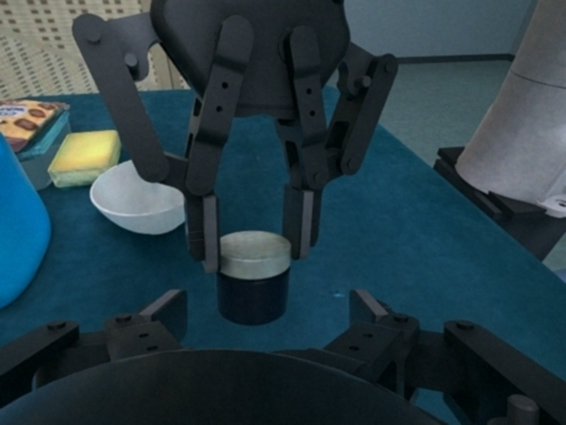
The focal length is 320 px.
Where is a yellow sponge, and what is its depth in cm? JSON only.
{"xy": [73, 155], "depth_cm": 42.6}
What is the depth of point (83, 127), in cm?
56.2
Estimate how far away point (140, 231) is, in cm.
32.5
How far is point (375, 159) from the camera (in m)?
0.503
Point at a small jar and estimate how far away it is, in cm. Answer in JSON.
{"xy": [233, 298], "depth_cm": 15.5}
